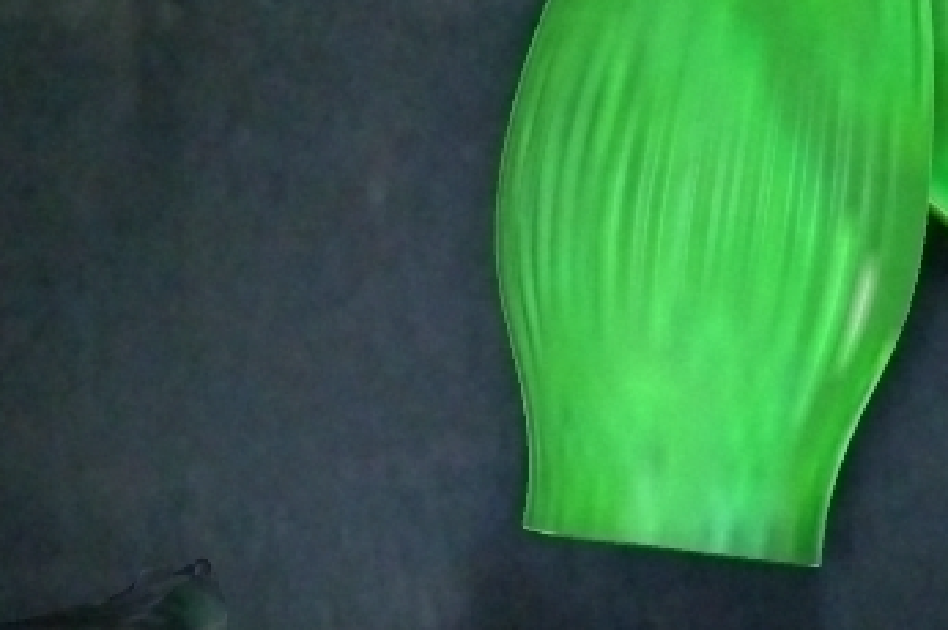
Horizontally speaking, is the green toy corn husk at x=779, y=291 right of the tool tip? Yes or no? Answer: Yes.
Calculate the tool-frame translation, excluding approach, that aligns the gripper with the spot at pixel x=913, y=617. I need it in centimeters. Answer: 2.8 centimeters right and 1.5 centimeters down.
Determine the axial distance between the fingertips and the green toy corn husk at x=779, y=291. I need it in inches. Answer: 0.7 inches.
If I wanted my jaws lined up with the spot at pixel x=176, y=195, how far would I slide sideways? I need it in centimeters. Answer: 3.6 centimeters left.
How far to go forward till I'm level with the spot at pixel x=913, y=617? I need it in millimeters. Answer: 19 millimeters.
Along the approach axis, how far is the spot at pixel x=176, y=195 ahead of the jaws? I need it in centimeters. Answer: 3.7 centimeters.
